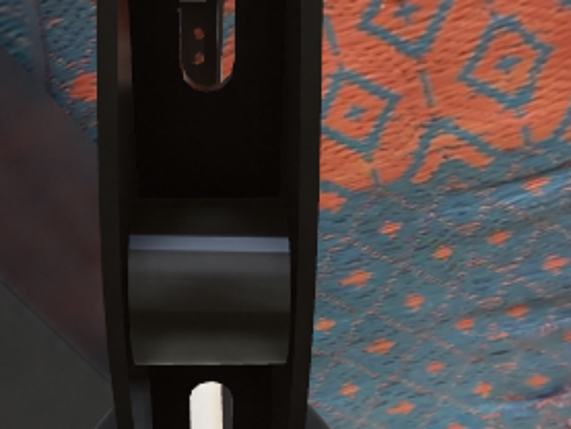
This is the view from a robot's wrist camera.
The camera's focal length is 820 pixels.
1. Is the surface at 308,17 set back farther from the camera than the black crossbar @ 213,186?
No.
2. Give me the range from the camera to the surface at 42,339. Give it in inches.
11.5
3. Which lies at a shorter distance from the camera: the surface at 104,273 or the surface at 46,372?
surface at 104,273
4. The surface at 238,184 — depth? Give it in inches.
3.6
